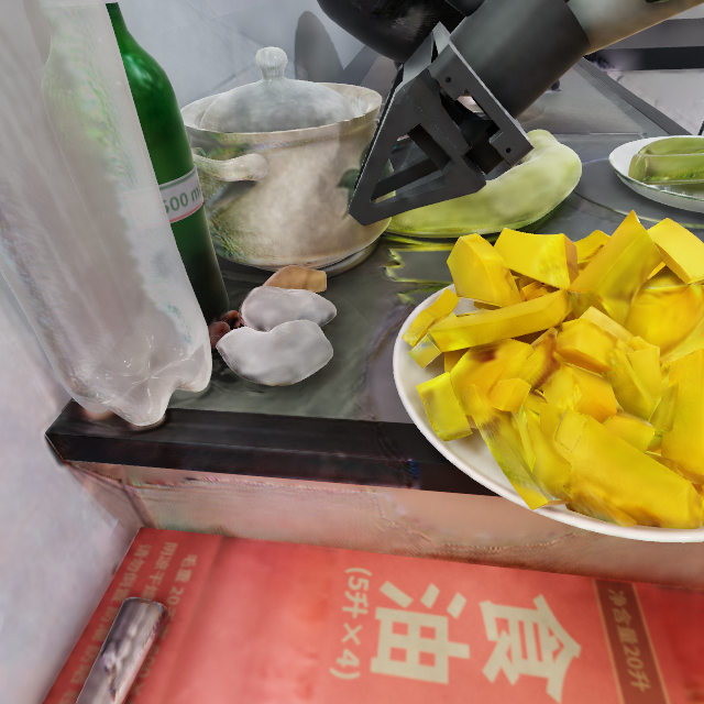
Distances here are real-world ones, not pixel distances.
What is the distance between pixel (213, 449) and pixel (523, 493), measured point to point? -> I get 164 mm.
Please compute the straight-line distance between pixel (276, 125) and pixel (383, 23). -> Straight line: 404 mm.
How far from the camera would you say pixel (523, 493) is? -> Around 186 mm.
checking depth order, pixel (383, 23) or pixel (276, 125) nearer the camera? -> Pixel (276, 125) is closer to the camera.
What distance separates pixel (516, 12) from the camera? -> That's 222 mm.
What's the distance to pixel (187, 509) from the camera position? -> 385 mm or so.
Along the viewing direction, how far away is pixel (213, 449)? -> 265 mm, roughly.
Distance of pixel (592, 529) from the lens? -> Maybe 180 mm.
